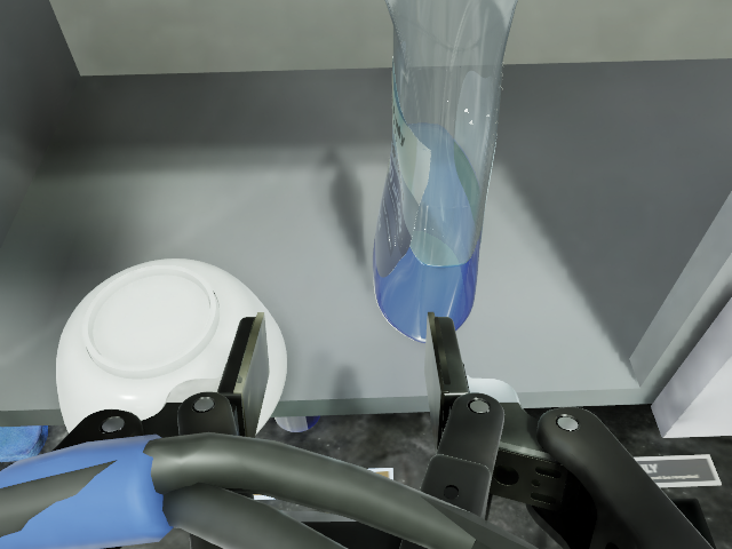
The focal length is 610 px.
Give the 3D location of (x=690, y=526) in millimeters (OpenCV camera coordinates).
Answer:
(58, 45, 109)

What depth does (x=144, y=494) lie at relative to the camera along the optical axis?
6.3 cm

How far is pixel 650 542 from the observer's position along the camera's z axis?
0.106 meters

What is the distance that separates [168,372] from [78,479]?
21.5 cm

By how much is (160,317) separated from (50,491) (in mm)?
232

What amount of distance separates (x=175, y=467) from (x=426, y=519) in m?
0.031

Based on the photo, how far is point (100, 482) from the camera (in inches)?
2.55

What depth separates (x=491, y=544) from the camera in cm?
7.9

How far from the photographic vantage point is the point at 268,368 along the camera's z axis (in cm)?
18.7

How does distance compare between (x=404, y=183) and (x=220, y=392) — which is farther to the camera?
(x=404, y=183)

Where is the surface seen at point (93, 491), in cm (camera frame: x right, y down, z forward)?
(-2.9, 2.3, 6.4)

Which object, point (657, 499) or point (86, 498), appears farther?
point (657, 499)

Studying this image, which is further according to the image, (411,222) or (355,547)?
(411,222)

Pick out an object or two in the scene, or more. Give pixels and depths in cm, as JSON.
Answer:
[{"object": "dishwashing liquid bottle", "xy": [434, 173], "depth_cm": 23.8}]

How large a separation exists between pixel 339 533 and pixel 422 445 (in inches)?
28.42

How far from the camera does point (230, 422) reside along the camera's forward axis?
13.5 cm

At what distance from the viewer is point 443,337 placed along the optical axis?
0.552ft

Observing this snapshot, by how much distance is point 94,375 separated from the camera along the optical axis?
0.272 meters
